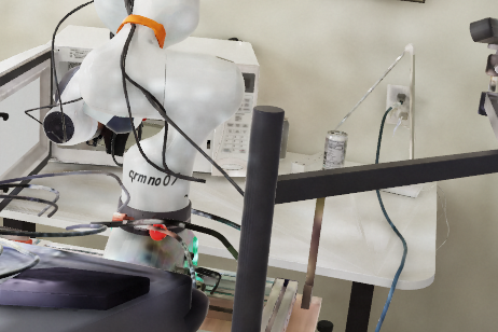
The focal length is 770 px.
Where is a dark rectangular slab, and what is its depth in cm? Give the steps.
Position in the image: (39, 288)
Edge pixels: (1, 284), (148, 292)
Size in the image = √((148 − 1)² + (292 − 284)²) = 147 px
True size ≈ 18.1 cm
Depth = focal length × true size / size in the image = 770 × 18.1 / 147 = 94.8 cm
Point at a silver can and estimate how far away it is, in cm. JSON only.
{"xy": [332, 161], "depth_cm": 195.5}
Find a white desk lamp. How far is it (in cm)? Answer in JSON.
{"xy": [412, 50], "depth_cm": 196.0}
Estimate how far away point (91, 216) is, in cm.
165.8
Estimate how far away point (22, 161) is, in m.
1.734
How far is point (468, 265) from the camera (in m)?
2.354
